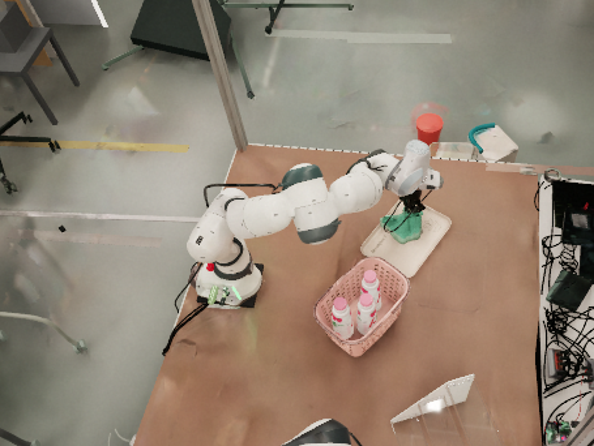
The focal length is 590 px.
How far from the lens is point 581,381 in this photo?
66.45 inches

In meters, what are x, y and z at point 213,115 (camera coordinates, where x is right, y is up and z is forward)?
(-0.507, 0.658, 3.629)

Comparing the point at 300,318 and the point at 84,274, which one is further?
the point at 84,274

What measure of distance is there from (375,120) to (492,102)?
0.71m

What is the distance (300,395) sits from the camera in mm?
1803

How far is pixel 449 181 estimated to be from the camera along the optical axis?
2.21 meters

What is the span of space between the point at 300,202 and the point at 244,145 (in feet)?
3.06

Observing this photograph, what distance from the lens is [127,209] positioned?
10.739 feet

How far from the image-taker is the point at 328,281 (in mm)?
2025

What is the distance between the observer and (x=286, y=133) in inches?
136.47

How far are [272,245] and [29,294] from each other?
1.55 metres

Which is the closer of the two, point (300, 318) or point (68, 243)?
point (300, 318)

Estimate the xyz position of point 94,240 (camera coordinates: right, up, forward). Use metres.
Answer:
(-1.060, -0.092, 3.173)

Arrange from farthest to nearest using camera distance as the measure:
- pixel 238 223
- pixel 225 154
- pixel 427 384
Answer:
1. pixel 225 154
2. pixel 427 384
3. pixel 238 223

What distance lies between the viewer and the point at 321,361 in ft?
6.09

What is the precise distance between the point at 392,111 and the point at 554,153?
954 millimetres

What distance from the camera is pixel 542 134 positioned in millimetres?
3226
